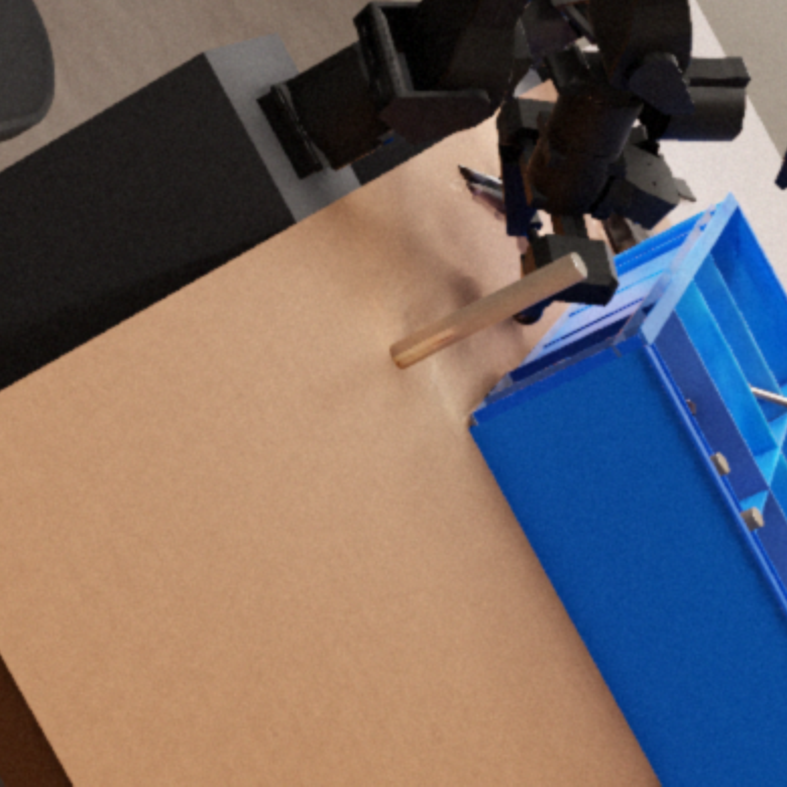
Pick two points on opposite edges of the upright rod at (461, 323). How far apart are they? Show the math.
True span ≈ 14.3 cm
Endpoints: (392, 359), (582, 263)
Span in the image = sqrt((582 - 392)^2 + (359 - 263)^2) = 213 px
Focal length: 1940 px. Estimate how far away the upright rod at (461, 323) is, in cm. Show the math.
Distance = focal length * true span / span in the image = 1940 * 14.3 / 213 = 130.2 cm
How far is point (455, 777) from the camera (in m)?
1.071
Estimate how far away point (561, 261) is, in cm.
123.1
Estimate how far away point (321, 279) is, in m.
1.233
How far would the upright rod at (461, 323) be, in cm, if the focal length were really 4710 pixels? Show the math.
Distance = focal length * true span / span in the image = 4710 * 14.3 / 213 = 316.2 cm
